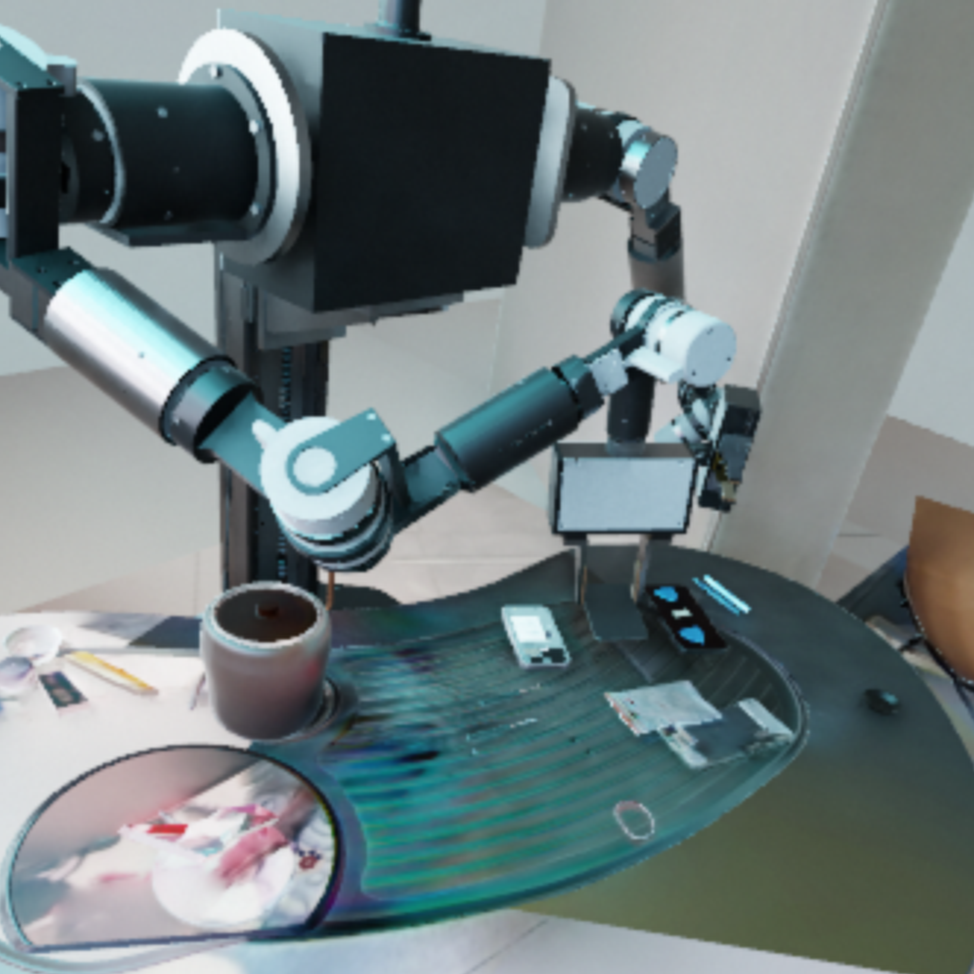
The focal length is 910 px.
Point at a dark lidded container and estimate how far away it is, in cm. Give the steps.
Location: (247, 685)
Opposite edges: (202, 663), (328, 663)
Apparent size = 328 - 202 = 126 px
Physical size: about 11.0 cm
Distance = focal length * physical size / apparent size = 910 * 11.0 / 126 = 79.4 cm
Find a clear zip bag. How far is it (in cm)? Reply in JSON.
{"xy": [649, 708], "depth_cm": 97.6}
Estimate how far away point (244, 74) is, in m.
0.828
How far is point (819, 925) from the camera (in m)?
0.775
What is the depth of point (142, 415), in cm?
71.1
